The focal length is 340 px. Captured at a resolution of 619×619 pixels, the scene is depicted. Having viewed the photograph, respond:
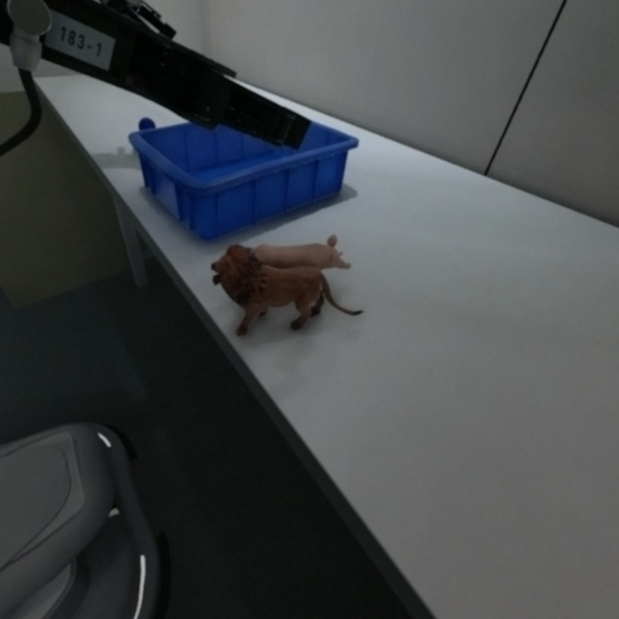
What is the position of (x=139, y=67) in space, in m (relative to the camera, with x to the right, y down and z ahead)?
(-0.094, -0.134, 0.153)

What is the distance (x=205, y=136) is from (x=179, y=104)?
357 mm

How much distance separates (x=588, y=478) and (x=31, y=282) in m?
1.46

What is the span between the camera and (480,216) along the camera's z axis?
1.474 ft

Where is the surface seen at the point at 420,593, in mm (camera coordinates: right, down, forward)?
(48, 124, 193)

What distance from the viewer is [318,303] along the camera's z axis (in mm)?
289

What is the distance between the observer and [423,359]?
0.927ft

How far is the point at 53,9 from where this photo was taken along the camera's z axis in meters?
0.09

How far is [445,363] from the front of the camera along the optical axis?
0.929 feet

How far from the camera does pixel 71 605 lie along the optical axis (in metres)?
0.61

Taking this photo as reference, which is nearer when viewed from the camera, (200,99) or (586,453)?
(200,99)

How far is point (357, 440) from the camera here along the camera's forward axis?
9.23 inches

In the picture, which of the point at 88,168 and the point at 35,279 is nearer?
the point at 88,168

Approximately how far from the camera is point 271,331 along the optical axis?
28.0 cm

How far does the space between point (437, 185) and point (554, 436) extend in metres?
0.37

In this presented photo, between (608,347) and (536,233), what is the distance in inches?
6.98

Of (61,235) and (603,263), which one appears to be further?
(61,235)
